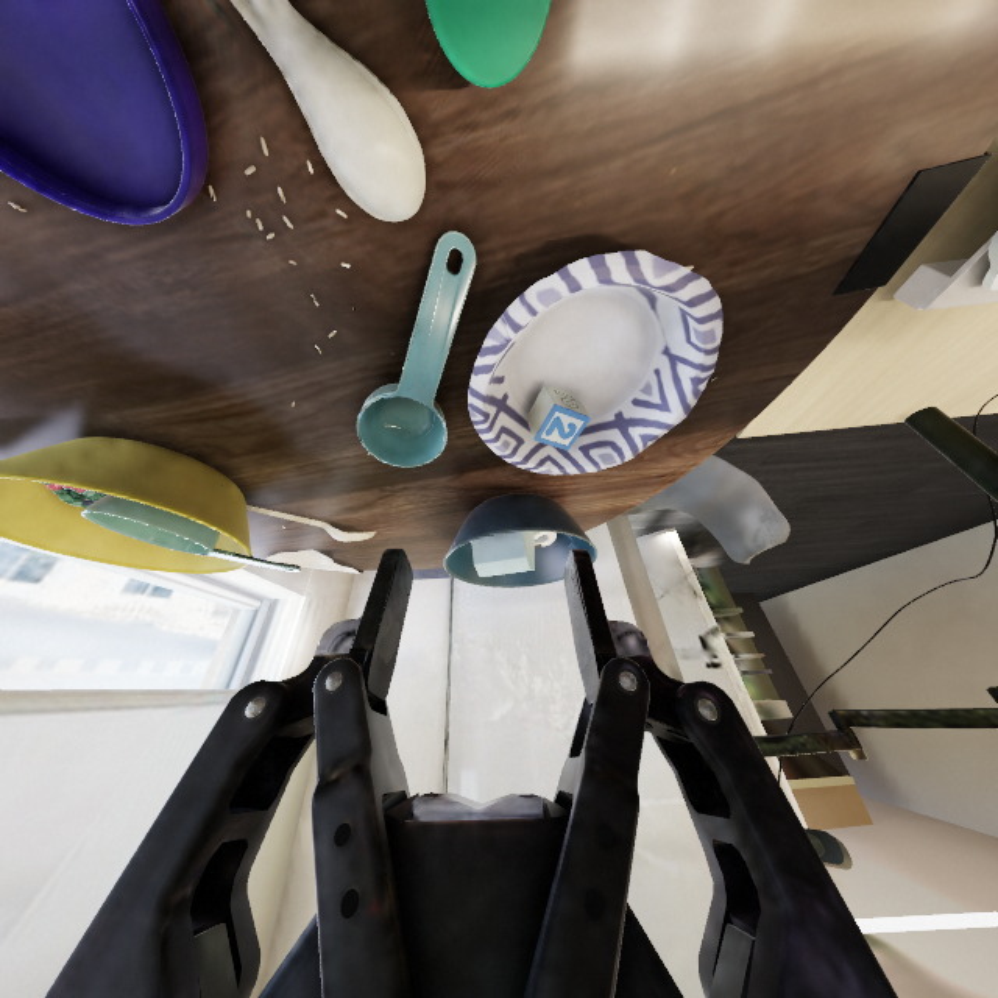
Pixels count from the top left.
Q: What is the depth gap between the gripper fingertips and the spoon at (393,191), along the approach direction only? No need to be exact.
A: 11 centimetres
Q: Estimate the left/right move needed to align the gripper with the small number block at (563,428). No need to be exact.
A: right 5 centimetres
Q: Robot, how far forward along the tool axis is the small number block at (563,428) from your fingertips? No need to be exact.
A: 11 centimetres
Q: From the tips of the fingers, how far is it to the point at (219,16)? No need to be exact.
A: 20 centimetres
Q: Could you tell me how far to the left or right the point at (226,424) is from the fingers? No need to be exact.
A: left 21 centimetres
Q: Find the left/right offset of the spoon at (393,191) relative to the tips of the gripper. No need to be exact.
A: left 4 centimetres
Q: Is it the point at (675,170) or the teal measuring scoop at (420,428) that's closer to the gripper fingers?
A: the teal measuring scoop
